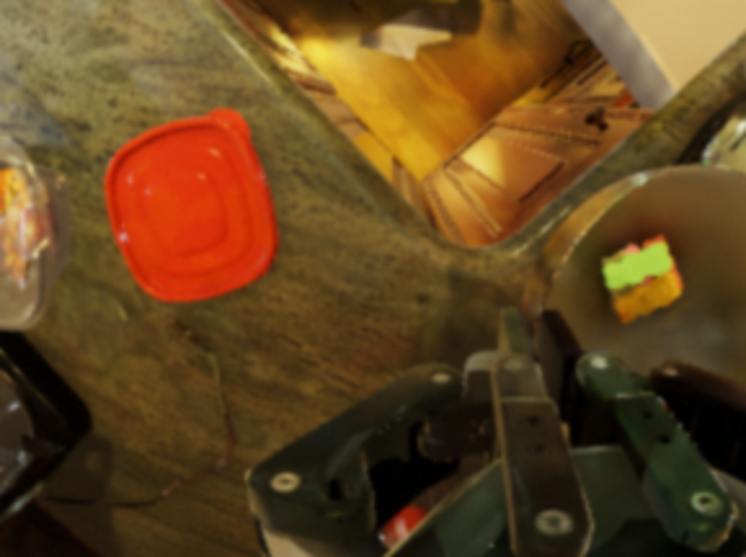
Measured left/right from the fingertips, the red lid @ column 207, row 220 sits 22.9 cm to the left.
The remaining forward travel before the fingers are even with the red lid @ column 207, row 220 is 24.2 cm.
